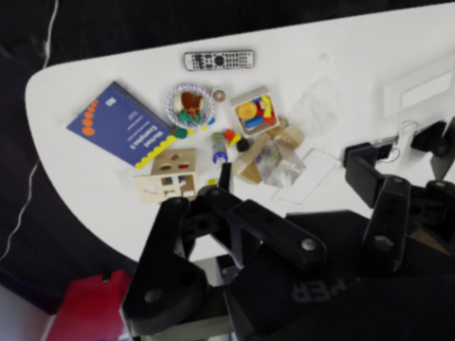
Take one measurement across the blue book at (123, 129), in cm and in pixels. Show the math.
Actual size ≈ 19.3 cm
Endpoints: (106, 151), (144, 105)
Size in the image = √((144 - 106)² + (151 - 105)²) = 60 px
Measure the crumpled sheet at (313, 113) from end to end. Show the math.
Actual size ≈ 18.4 cm
Endpoints: (299, 126), (337, 94)
Size in the image = √((337 - 299)² + (126 - 94)²) = 50 px
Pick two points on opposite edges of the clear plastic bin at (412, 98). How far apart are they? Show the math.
Actual size ≈ 20.7 cm
Endpoints: (430, 66), (452, 114)
Size in the image = √((452 - 430)² + (114 - 66)²) = 53 px
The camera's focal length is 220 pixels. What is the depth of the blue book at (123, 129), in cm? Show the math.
Depth = focal length × actual size / size in the image = 220 × 19.3 / 60 = 70.8 cm
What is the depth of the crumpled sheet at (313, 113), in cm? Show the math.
Depth = focal length × actual size / size in the image = 220 × 18.4 / 50 = 81.0 cm
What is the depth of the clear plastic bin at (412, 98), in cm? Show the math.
Depth = focal length × actual size / size in the image = 220 × 20.7 / 53 = 85.9 cm
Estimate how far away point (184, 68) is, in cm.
65.1
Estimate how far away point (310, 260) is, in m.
0.07
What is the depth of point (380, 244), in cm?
7.1
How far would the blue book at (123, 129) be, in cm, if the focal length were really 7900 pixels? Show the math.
Depth = focal length × actual size / size in the image = 7900 × 19.3 / 60 = 2541.2 cm
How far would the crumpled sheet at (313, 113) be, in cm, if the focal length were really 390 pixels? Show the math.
Depth = focal length × actual size / size in the image = 390 × 18.4 / 50 = 143.5 cm
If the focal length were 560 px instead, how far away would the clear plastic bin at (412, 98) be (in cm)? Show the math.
Depth = focal length × actual size / size in the image = 560 × 20.7 / 53 = 218.7 cm
